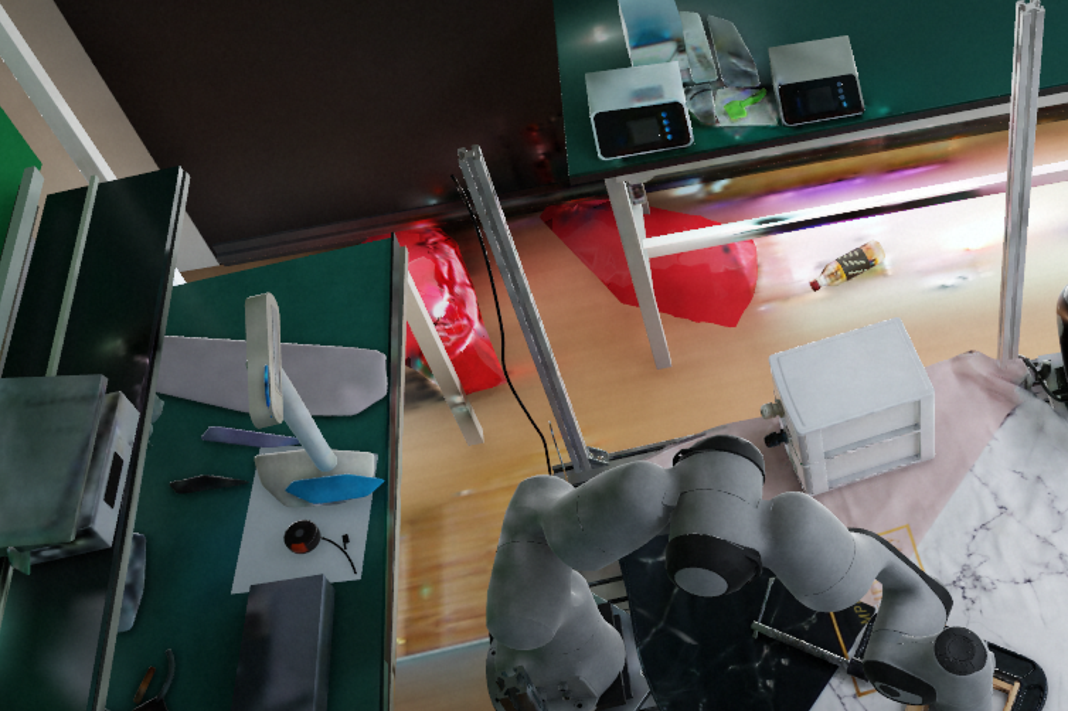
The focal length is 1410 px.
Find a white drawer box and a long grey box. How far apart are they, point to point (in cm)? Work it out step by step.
White drawer box: pixel (859, 384), depth ≈ 231.5 cm
Long grey box: pixel (295, 639), depth ≈ 232.2 cm
Difference in the image plane ≈ 102.2 cm
Depth difference = 232.2 - 231.5 = 0.7 cm
Distance = √(difference in the image plane² + depth difference²) = √(102.2² + 0.7²) = 102.2 cm
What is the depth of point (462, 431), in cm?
344.9
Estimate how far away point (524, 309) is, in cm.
216.7
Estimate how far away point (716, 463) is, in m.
1.79
